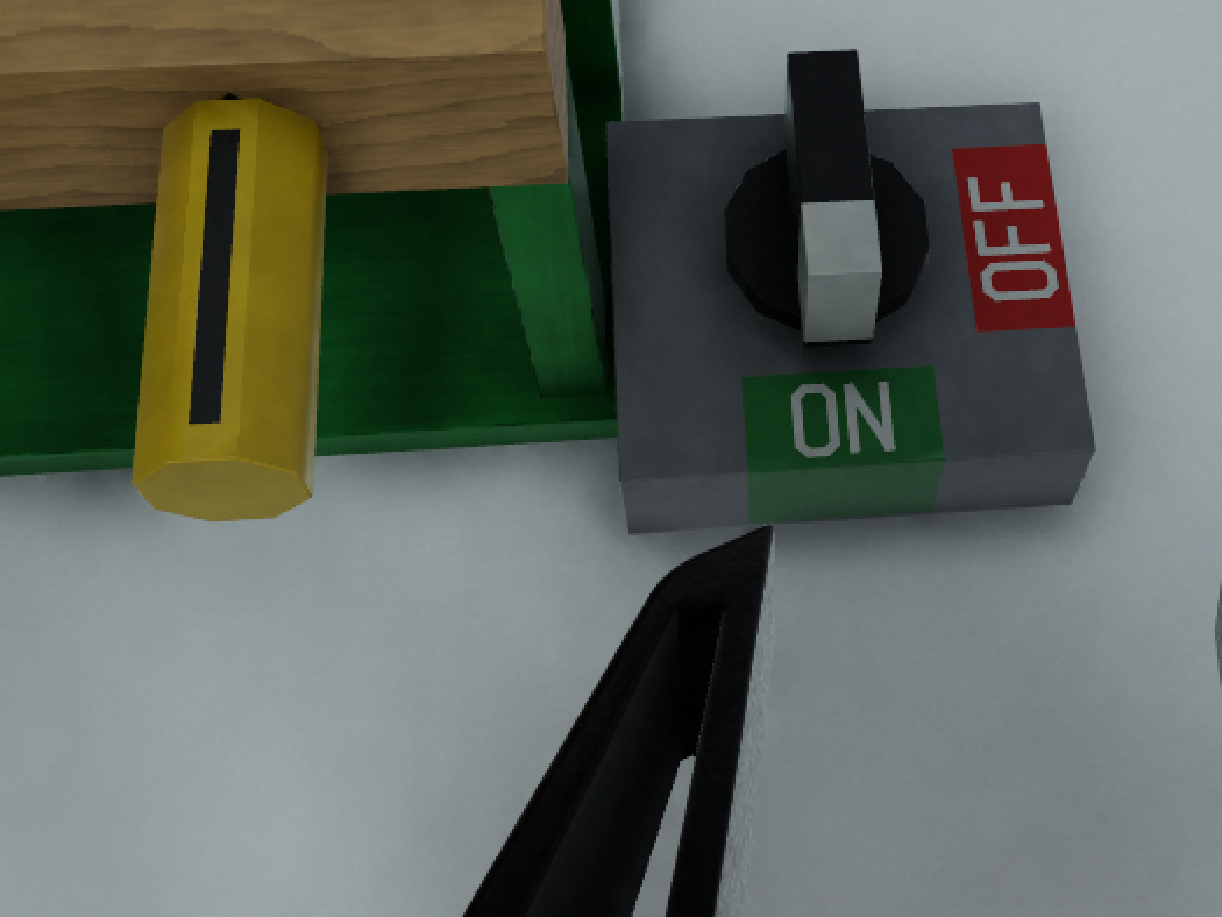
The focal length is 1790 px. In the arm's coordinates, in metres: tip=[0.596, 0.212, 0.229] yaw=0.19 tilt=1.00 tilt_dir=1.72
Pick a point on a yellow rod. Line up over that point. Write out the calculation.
Yellow rod: at (240, 441)
Going straight down, the gripper lands at: (875, 900)
Gap right in the picture ≈ -0.068 m
Gap up in the picture ≈ 0.025 m
Picture right, in the arm's axes = (cos(yaw), sin(yaw)) = (cos(0.19), sin(0.19)) = (0.982, 0.189)
Picture up, in the arm's axes = (-sin(yaw), cos(yaw)) = (-0.189, 0.982)
Move = gap right × picture right + gap up × picture up = -0.068 × (0.982, 0.189) + 0.025 × (-0.189, 0.982) = (-0.072, 0.012) m
New position = tip + move = (0.596, 0.212) + (-0.072, 0.012) = (0.524, 0.224) m
Distance to move = √((-0.072)² + 0.012²) = 0.073 m
Lined up before the move (within 0.02 m)? 0.073 ≥ 0.02, so no
